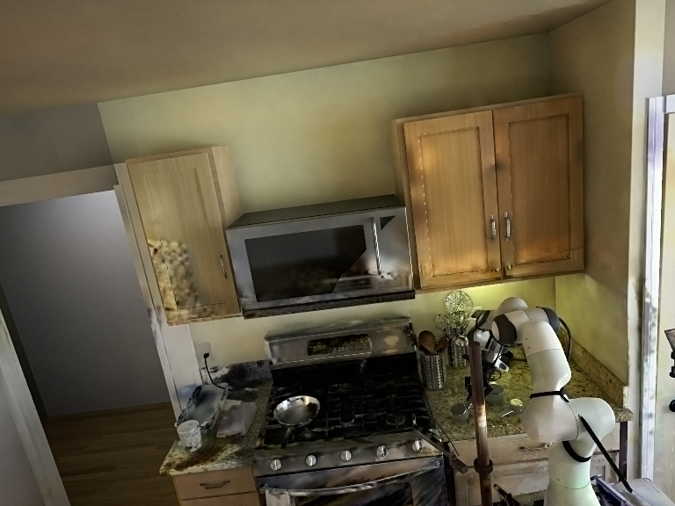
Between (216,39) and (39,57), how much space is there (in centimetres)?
45.9

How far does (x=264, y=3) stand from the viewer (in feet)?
3.32

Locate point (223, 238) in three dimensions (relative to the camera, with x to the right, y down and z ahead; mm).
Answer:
(-494, -63, 1955)

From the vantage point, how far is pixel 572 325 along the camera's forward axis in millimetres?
2205

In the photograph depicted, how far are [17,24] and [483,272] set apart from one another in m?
1.77

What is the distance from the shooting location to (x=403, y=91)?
210.9 cm

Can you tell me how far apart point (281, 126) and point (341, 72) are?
375mm

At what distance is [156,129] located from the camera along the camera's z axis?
2.16 metres

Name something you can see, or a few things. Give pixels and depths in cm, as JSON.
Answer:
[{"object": "stove grate", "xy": [265, 421], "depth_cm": 204.8}, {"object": "folded cloth", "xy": [240, 418], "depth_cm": 209.1}, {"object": "tray", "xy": [206, 407], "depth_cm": 226.8}, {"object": "cabinet door", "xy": [455, 203], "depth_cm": 192.1}]

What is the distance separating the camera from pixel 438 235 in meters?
1.96

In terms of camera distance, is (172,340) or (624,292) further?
(172,340)

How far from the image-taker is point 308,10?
112.7cm

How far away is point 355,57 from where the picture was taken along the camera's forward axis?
1943 mm

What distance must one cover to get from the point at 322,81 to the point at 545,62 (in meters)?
1.03

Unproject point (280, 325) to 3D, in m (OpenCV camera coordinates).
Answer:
(-0.304, 0.389, 2.415)

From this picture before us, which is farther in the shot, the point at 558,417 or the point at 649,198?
the point at 649,198

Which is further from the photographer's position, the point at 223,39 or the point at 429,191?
the point at 429,191

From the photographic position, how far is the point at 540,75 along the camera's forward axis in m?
2.09
